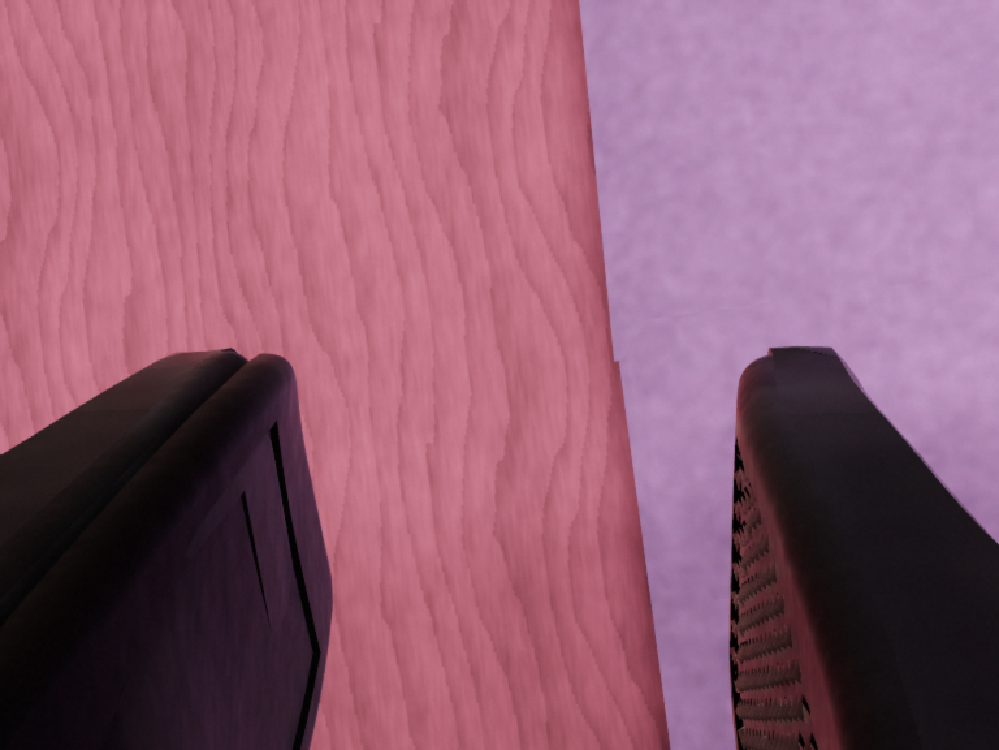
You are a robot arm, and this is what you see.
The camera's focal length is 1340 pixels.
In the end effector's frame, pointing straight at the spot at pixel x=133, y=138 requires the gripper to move down.
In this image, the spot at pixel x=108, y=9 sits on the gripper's left.
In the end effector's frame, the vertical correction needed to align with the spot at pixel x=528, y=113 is 1.7 cm down.
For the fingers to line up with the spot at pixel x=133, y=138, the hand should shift 7.4 cm to the left.
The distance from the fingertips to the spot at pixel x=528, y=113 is 11.9 cm.
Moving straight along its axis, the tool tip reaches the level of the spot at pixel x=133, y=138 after 13.0 cm.
